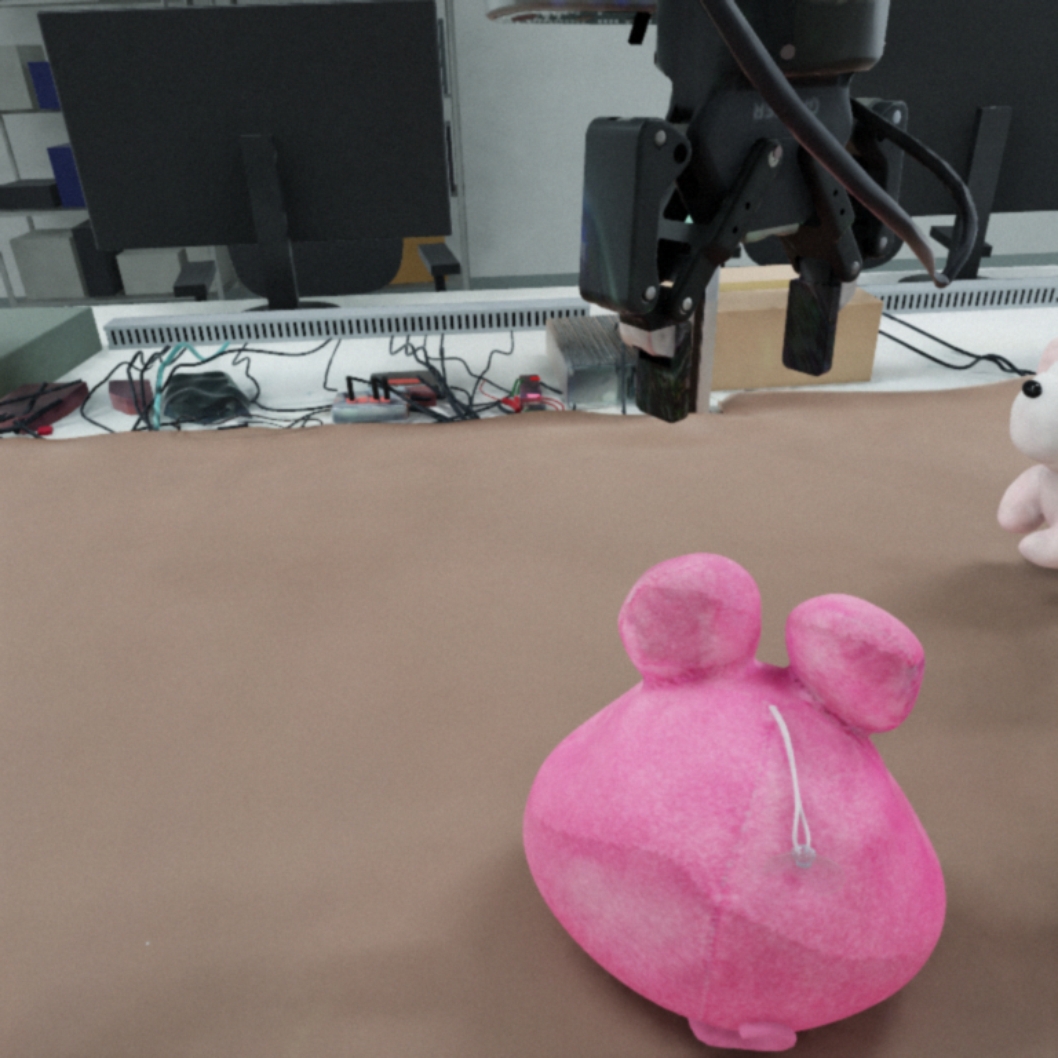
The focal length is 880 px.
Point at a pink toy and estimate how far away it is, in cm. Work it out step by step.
Position in the image: (722, 818)
Edges: (662, 1006), (866, 602)
Span in the image = √((866 − 662)² + (1006 − 602)²) = 453 px
Real span ≈ 19.7 cm
Distance = focal length × real span / span in the image = 880 × 19.7 / 453 = 38.3 cm
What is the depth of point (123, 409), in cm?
117.0
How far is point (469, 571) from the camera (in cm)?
77.5
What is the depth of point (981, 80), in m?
1.431
